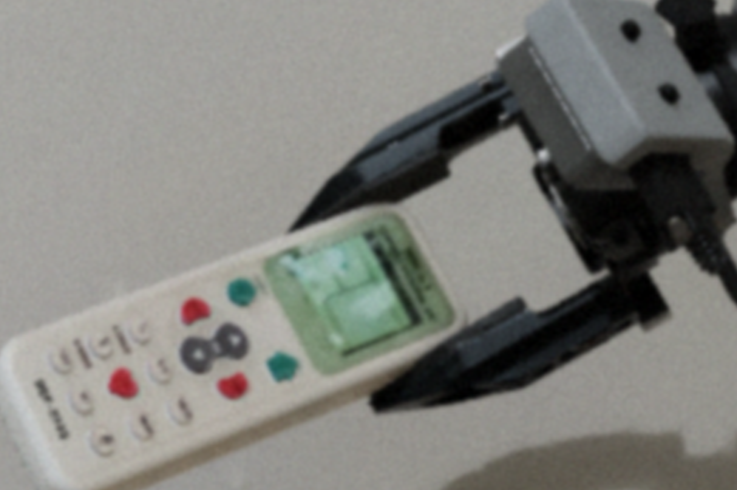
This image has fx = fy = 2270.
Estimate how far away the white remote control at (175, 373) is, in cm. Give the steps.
True size ≈ 13.3 cm
Edges: (14, 440), (441, 264)
Size in pixels = √((441 - 14)² + (440 - 264)²) = 462 px
Depth = focal length × true size / size in pixels = 2270 × 13.3 / 462 = 65.3 cm
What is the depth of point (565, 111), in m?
0.572
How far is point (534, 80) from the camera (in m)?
0.578
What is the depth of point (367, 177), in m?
0.646
